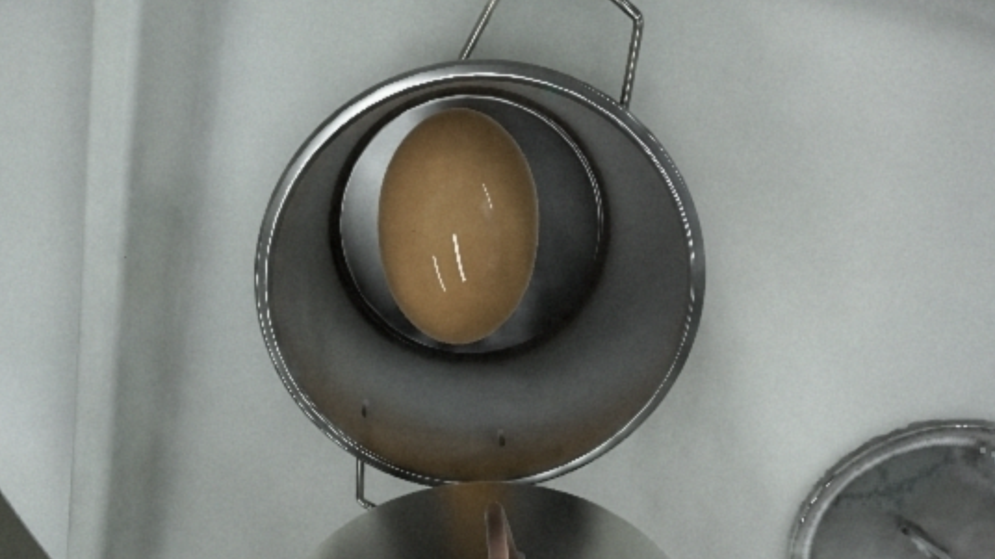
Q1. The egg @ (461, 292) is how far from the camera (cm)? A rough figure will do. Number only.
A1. 16

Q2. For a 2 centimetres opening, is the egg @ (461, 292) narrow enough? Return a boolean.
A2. False

